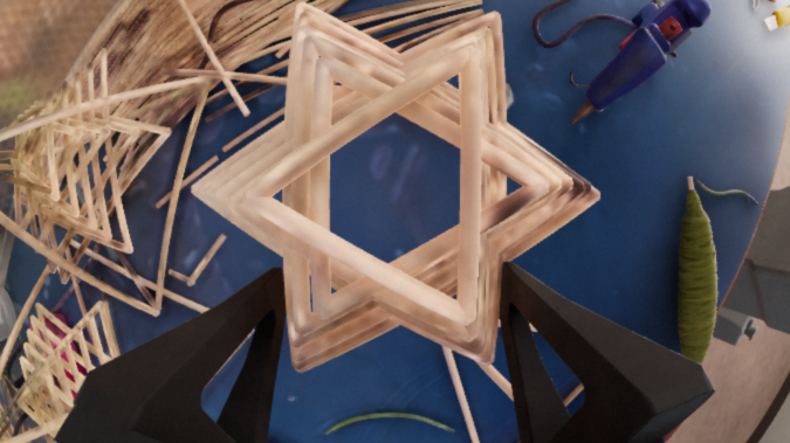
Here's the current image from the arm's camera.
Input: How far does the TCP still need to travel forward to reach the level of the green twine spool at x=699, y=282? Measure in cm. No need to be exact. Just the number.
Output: 4
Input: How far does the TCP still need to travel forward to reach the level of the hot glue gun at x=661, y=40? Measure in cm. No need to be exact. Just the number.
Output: 8
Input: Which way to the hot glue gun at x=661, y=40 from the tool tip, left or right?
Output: right
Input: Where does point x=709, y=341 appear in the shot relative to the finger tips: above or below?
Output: Below
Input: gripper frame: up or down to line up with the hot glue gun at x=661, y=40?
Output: up
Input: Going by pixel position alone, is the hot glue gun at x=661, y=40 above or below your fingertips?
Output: Above
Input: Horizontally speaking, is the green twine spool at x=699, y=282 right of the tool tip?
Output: Yes
